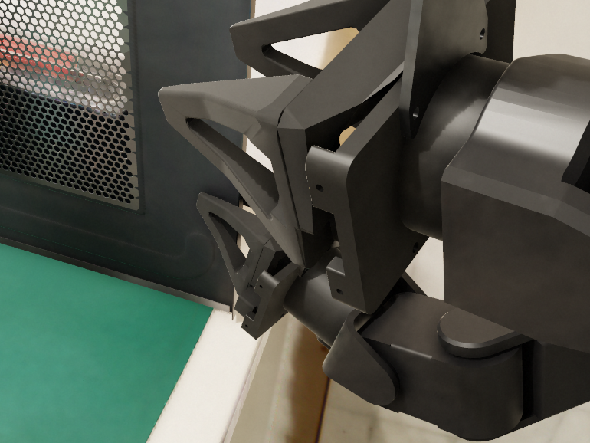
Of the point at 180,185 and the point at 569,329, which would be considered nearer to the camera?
the point at 569,329

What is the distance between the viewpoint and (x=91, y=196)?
23.90 inches

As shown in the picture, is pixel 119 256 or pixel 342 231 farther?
pixel 119 256

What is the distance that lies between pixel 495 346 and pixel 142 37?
0.967 ft

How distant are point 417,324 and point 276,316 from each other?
0.10 m

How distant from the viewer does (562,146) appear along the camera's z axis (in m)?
0.19

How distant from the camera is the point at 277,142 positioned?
0.22 m

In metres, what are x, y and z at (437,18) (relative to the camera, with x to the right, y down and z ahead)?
(0.037, -0.053, 0.204)

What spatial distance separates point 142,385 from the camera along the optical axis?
22.28 inches

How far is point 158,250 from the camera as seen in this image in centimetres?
62.1

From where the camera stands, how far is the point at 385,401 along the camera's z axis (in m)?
0.50

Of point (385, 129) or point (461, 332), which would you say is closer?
point (385, 129)

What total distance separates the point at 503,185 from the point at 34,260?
0.55 m

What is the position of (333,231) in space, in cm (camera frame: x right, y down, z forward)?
(1.3, 0.3, 26.0)

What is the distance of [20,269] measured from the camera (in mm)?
651

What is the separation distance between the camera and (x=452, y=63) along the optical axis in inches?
8.71
